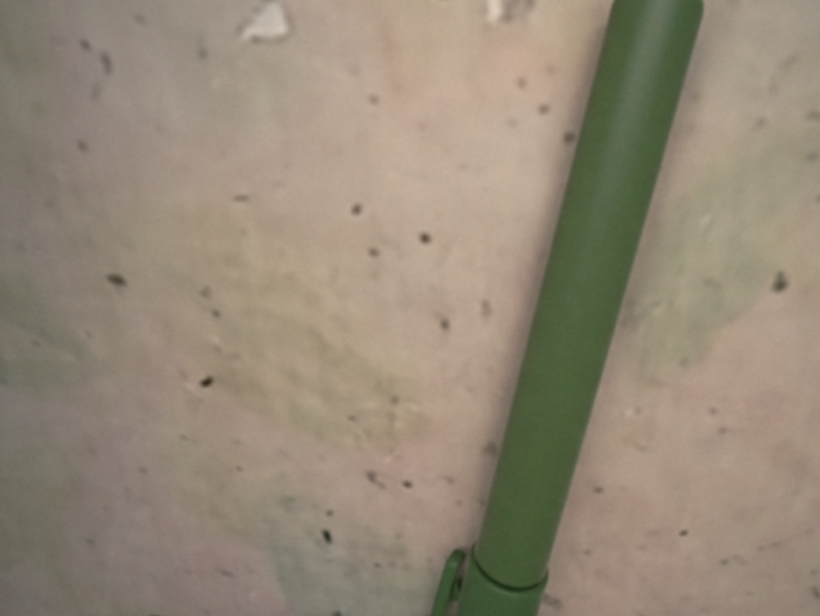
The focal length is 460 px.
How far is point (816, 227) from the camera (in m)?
0.062
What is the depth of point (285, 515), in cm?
8.3
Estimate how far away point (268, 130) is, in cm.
6.4
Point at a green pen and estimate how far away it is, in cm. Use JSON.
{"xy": [594, 201], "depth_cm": 5.4}
